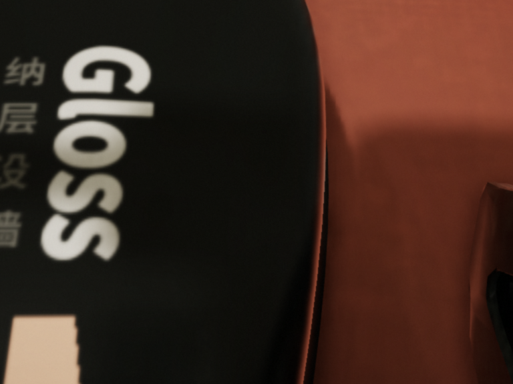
[request] Seen from my wrist camera, is the point at x=381, y=57 above or below my line, and how far, in inches?
[reply] up by 0.4 inches
[request] distance gripper fingertips→the point at x=501, y=181?
[a] 0.6 inches
[b] 0.9 inches
[c] 2.3 inches
[d] 1.5 inches
[reply] c
[request] how far do the fingers have to go forward to get to the point at x=381, y=57
[a] 1.8 inches
[b] 2.9 inches
[c] 4.6 inches
[reply] a
[request] For the point at x=381, y=57, what's the left/right correction for the gripper?
[a] left by 1.4 inches
[b] right by 1.4 inches
[reply] b
